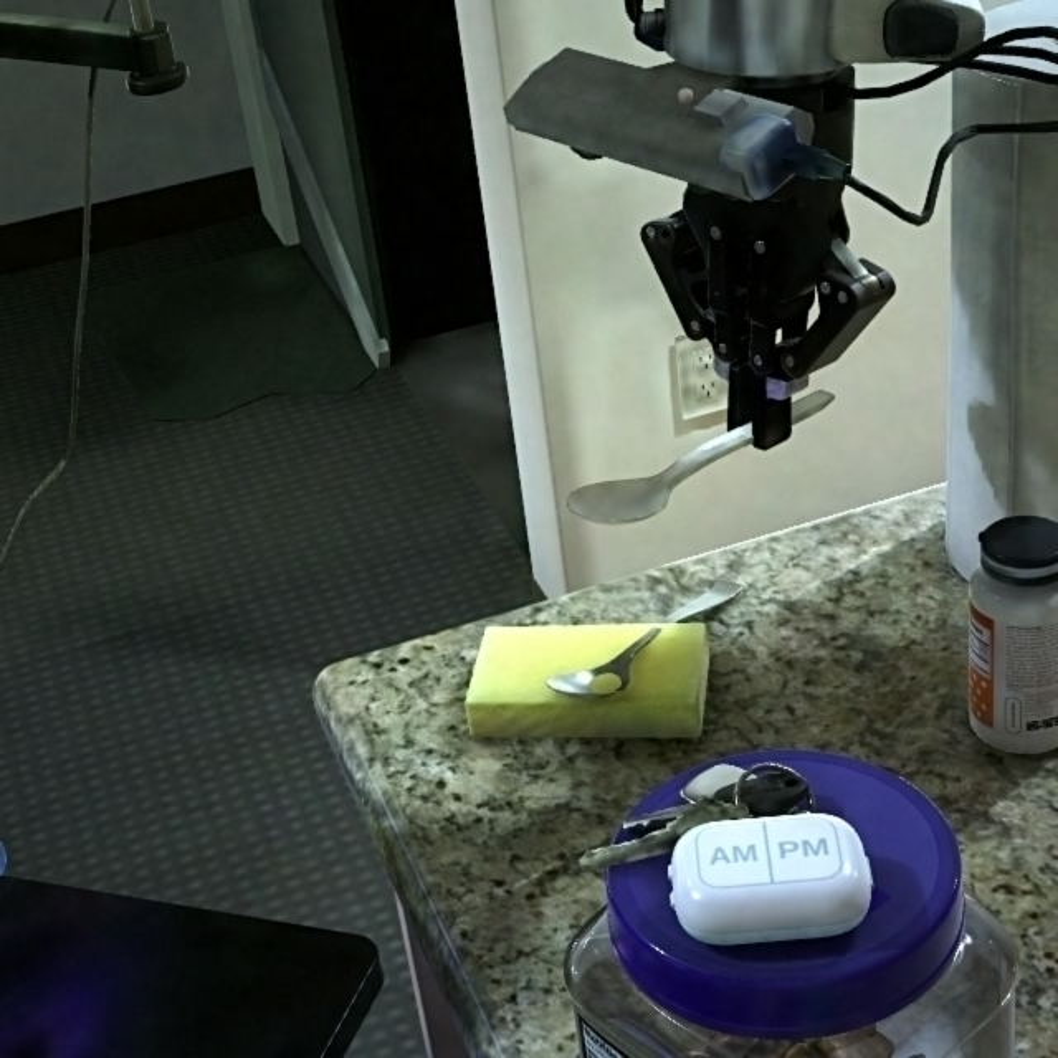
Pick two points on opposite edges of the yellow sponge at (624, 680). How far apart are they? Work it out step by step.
Physical span ~ 11.7 cm
Opposite edges: (471, 680), (707, 680)
Span in the image = 707 - 471 = 236 px
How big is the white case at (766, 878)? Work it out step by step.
Physical span ~ 6.0 cm
Opposite edges: (672, 887), (870, 870)
Span in the image = sqrt((870 - 672)**2 + (887 - 870)**2) = 199 px
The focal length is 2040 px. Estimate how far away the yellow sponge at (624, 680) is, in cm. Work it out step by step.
Distance = focal length * physical span / span in the image = 2040 * 11.7 / 236 = 101.1 cm
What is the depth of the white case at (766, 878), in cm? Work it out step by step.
Distance = focal length * physical span / span in the image = 2040 * 6.0 / 199 = 61.5 cm
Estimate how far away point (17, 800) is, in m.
2.612
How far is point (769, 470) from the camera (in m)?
2.595
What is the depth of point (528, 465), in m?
2.596
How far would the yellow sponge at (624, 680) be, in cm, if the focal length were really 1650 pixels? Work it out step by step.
Distance = focal length * physical span / span in the image = 1650 * 11.7 / 236 = 81.8 cm
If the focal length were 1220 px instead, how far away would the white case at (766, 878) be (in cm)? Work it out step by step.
Distance = focal length * physical span / span in the image = 1220 * 6.0 / 199 = 36.8 cm
